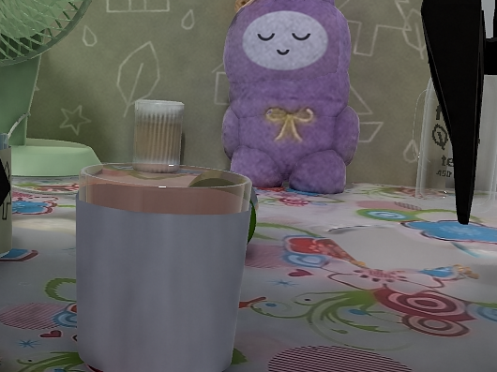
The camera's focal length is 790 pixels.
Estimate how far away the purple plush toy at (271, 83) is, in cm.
80.3
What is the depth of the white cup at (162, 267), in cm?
30.7
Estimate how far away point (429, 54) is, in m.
0.320
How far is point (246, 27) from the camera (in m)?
0.803
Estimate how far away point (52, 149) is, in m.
0.826
